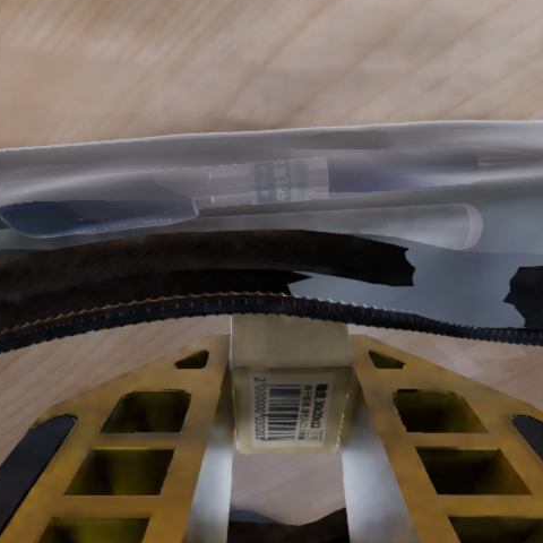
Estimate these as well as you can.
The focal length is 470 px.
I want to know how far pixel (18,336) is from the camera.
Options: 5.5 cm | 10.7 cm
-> 5.5 cm
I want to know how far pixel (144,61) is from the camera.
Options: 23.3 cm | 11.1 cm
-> 11.1 cm
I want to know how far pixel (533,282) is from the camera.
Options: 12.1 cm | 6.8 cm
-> 6.8 cm
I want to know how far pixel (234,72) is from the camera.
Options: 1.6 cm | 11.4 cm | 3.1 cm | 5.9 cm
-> 11.4 cm
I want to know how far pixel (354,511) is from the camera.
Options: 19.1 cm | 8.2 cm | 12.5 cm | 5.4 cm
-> 8.2 cm
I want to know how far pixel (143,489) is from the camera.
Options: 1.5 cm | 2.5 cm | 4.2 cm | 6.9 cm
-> 6.9 cm
